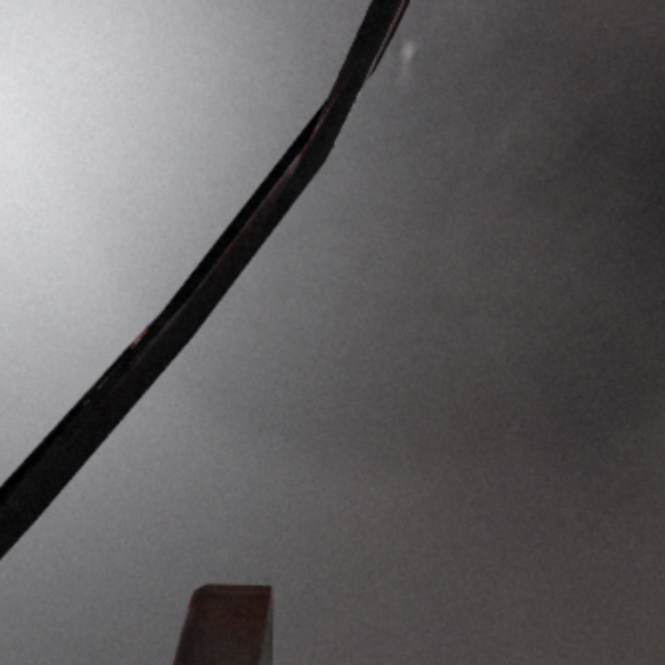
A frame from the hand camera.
(1) I'm wondering how far the spot at pixel (239, 257) is from the spot at pixel (331, 530). I need it in mm. Reply in plain English.
Solution: They're about 240 mm apart.
(2) From where this photo was taken, how far away is the spot at pixel (239, 257)? I need it in mm. Reply in plain English.
Solution: Looks like 120 mm.
(3) The spot at pixel (160, 180) or the spot at pixel (331, 530): which one is nearer the camera? Reply in plain English.
Solution: Pretty sure it's the spot at pixel (160, 180).
(4) What depth does the camera see the spot at pixel (327, 285) at? I need it in mm. Reply in plain English.
Solution: Depth: 317 mm.
(5) At what distance from the camera does the spot at pixel (251, 381) appear? I need it in mm. Reply in plain English.
Solution: 331 mm, roughly.
(6) Find the distance between the spot at pixel (220, 399) and the camera. I need it in mm. Reply in plain English.
Solution: I'd say 334 mm.
(7) What's the camera depth reading for the spot at pixel (20, 409)? I need it in mm. Reply in plain English.
Solution: About 336 mm from the camera.
